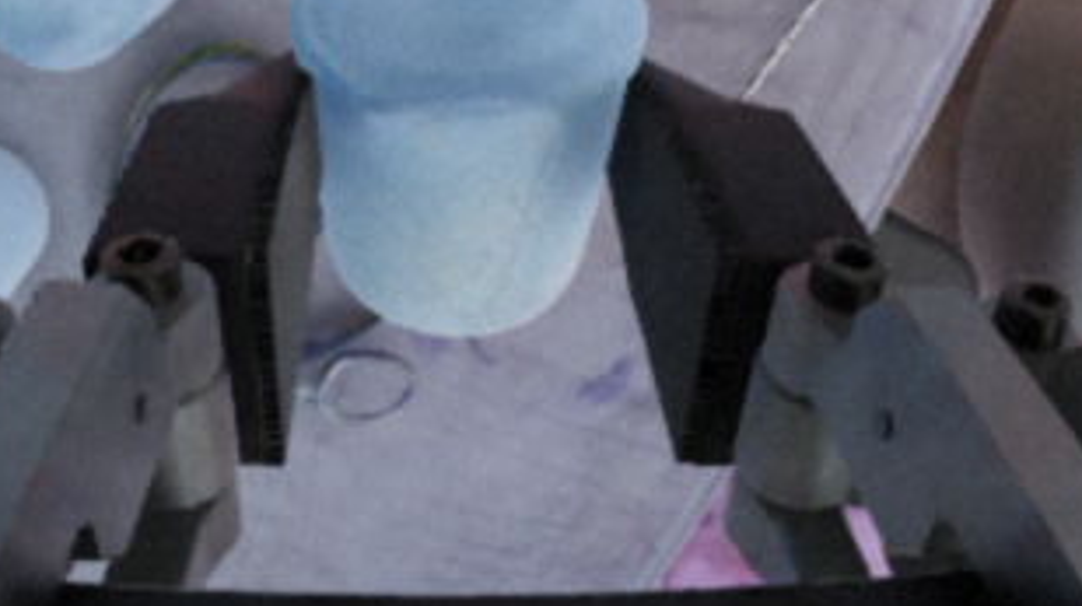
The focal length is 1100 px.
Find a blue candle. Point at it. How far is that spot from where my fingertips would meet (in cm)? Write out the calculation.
Where the fingertips would meet: pixel (461, 64), depth ~ 13.2 cm
Blue candle: pixel (498, 75), depth ~ 10.5 cm
Ahead = object depth - fingertip depth = 10.5 - 13.2 = -2.7 cm
Right of the fingertips ~ 0.2 cm
Down from the fingertips ~ 0.6 cm
Distance = sqrt(ahead**2 + right**2 + down**2) = sqrt((-2.7)**2 + 0.2**2 + 0.6**2) = 2.8 cm
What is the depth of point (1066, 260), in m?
0.713
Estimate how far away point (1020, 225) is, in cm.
75.3
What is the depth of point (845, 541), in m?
0.073
